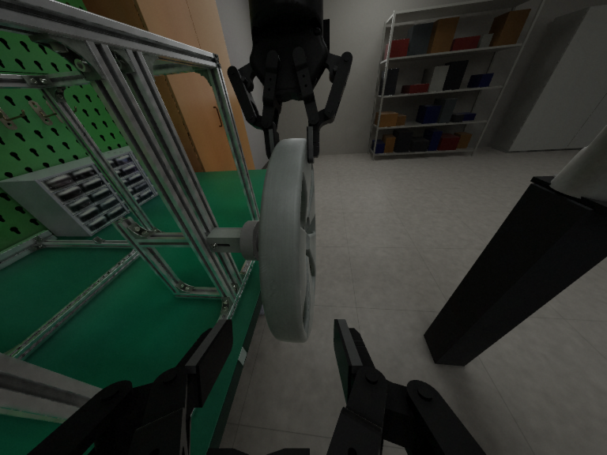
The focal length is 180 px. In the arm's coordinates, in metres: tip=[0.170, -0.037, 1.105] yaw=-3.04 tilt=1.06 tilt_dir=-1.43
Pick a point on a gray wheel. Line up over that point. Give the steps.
Gray wheel: at (290, 294)
Where the gripper would land: (319, 449)
Offset right in the picture ≈ 0.002 m
Offset up in the picture ≈ 0.037 m
Picture right, in the arm's axes = (cos(yaw), sin(yaw)) = (cos(-3.04), sin(-3.04)) = (-0.995, -0.101)
Picture up, in the arm's axes = (-sin(yaw), cos(yaw)) = (0.101, -0.995)
Move = offset right × picture right + offset up × picture up = 0.002 × (-0.995, -0.101) + 0.037 × (0.101, -0.995) = (0.002, -0.037) m
Target = tip + move = (0.170, -0.037) + (0.002, -0.037) = (0.172, -0.074) m
Length of the move = √(0.002² + (-0.037)²) = 0.037 m
Lined up already (within 0.02 m)? 0.037 ≥ 0.02, so no
